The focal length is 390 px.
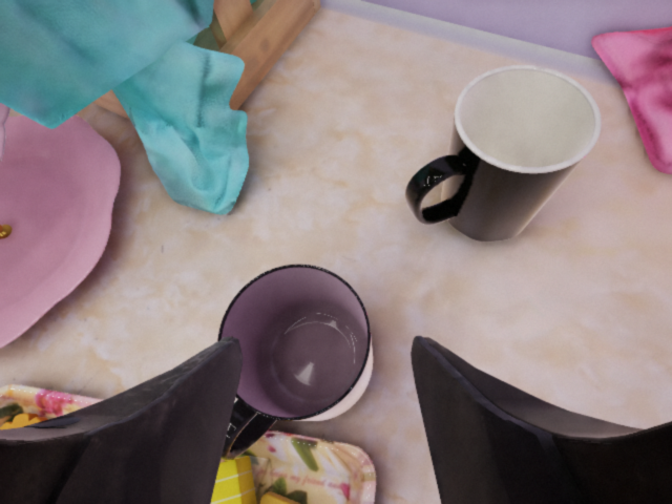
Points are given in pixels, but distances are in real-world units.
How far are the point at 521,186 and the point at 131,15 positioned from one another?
28.8 centimetres

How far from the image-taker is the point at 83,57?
0.863 feet

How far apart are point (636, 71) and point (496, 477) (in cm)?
43.8

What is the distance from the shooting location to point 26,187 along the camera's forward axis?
0.404 metres

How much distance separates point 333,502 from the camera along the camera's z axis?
26.1cm

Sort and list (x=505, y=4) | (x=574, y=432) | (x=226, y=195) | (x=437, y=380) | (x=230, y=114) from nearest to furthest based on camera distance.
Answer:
(x=574, y=432) < (x=437, y=380) < (x=230, y=114) < (x=226, y=195) < (x=505, y=4)

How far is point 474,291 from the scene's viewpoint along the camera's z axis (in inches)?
12.24

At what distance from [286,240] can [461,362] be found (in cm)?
25.6

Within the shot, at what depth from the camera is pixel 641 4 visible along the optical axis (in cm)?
34.5

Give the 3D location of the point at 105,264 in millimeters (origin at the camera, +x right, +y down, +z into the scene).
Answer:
(-212, 11, 360)

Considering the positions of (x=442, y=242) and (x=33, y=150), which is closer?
(x=442, y=242)

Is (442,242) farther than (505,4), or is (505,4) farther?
(505,4)

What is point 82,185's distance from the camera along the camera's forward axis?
39.2 cm

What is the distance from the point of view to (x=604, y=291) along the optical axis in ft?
0.983

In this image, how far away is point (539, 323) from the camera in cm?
29.5

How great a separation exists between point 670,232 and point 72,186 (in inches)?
21.38

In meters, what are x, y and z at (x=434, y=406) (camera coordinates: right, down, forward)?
(0.029, 0.046, 0.117)
